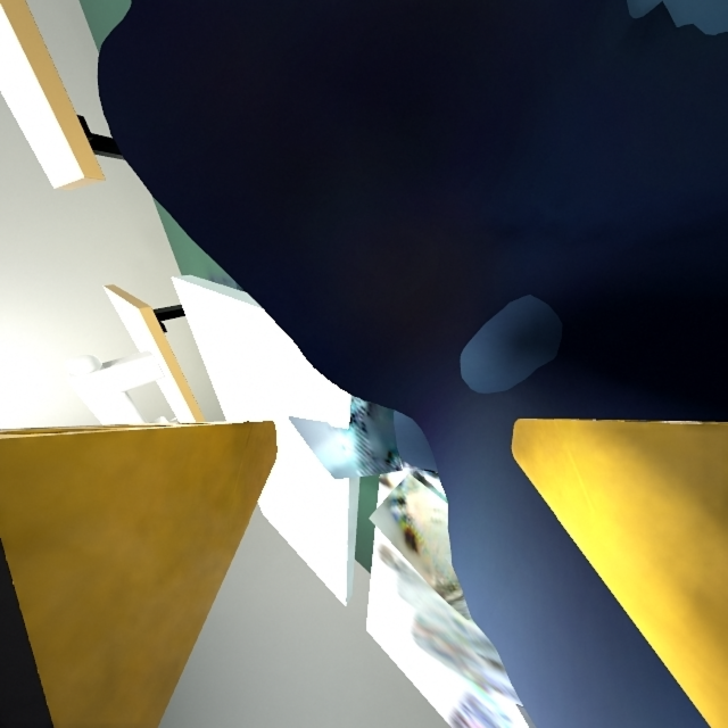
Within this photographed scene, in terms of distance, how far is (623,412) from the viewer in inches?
4.78

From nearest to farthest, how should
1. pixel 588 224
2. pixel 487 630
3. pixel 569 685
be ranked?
pixel 588 224, pixel 569 685, pixel 487 630

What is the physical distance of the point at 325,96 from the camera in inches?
4.28

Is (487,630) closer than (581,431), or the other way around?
(581,431)

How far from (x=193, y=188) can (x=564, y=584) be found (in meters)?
0.334

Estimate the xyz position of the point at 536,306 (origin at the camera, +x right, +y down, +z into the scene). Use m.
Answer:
(0.114, -0.038, 0.144)

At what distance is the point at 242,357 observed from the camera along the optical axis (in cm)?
44.5

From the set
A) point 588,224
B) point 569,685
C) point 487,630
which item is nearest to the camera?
point 588,224

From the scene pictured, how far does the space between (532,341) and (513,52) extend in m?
0.140

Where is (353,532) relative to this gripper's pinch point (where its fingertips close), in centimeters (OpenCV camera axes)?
(-3.9, 39.1, 46.1)

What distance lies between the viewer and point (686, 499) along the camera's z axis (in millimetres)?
38

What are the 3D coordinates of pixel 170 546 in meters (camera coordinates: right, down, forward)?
(-0.034, 0.032, 0.038)

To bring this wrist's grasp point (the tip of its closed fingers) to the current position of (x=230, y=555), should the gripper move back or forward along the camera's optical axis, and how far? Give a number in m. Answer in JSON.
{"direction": "back", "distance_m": 0.026}

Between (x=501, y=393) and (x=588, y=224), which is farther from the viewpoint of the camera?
(x=501, y=393)

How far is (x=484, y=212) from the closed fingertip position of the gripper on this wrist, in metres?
0.138

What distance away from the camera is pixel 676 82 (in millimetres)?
84

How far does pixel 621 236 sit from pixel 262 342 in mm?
402

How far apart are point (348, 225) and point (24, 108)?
1.188 m

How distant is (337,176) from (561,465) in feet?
0.557

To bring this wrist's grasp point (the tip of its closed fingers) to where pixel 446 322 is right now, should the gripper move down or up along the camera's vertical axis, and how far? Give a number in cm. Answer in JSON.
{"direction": "up", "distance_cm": 6.1}

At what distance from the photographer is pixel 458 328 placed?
173 millimetres

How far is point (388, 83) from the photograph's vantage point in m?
0.105

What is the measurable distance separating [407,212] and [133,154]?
0.502 feet

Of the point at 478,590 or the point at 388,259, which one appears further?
the point at 478,590

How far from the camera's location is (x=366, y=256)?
0.498ft

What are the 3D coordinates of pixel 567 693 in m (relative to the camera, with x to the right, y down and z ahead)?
(0.132, 0.214, 0.142)

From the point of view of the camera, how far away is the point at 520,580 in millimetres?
159
